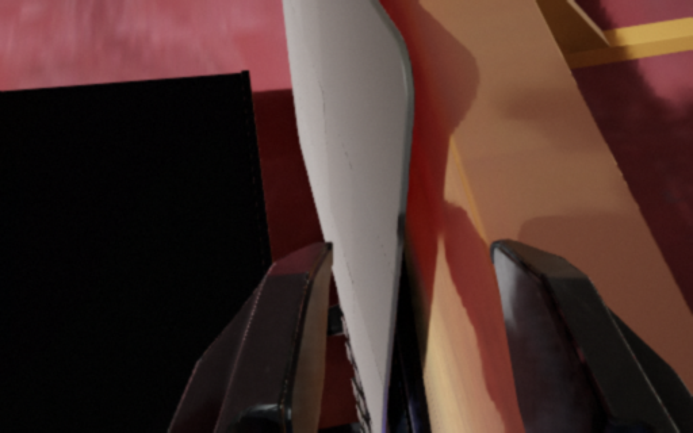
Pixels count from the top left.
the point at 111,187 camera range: 55.8 centimetres
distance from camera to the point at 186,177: 57.0 centimetres
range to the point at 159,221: 54.9 centimetres
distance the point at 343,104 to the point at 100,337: 42.0 centimetres
